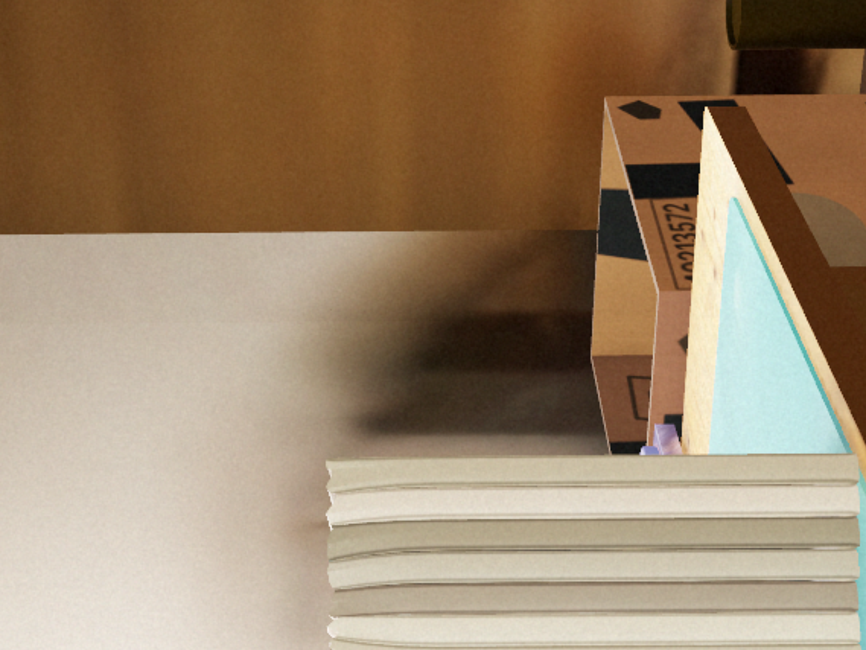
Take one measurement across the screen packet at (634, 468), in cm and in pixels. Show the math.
Physical size ≈ 16.3 cm
Endpoints: (328, 480), (858, 460)
Size in pixels = √((858 − 328)² + (480 − 460)²) = 530 px
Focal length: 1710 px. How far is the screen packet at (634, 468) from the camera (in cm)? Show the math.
Distance from the camera = focal length × physical size / size in pixels = 1710 × 16.3 / 530 = 52.6 cm
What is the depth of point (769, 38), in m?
1.171
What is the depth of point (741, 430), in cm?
70.7
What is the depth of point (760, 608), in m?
0.527
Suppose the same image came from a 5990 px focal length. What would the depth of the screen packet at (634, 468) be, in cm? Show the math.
Distance from the camera = focal length × physical size / size in pixels = 5990 × 16.3 / 530 = 184.2 cm
